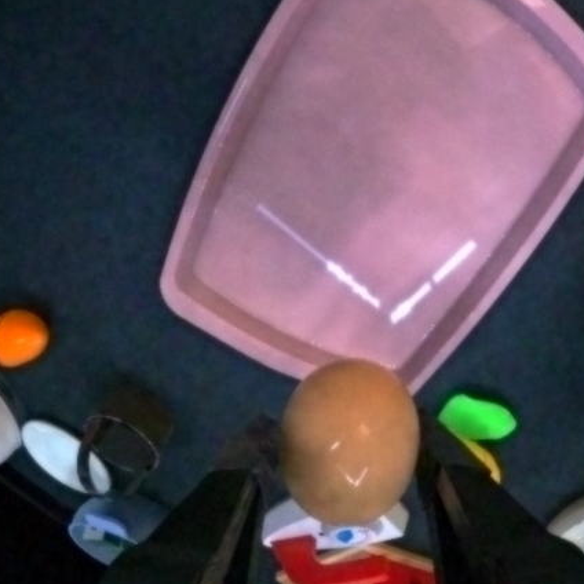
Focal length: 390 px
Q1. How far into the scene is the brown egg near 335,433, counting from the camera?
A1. around 0.087 m

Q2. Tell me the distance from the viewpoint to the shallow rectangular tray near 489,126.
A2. around 0.142 m

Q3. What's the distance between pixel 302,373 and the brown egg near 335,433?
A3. around 0.116 m

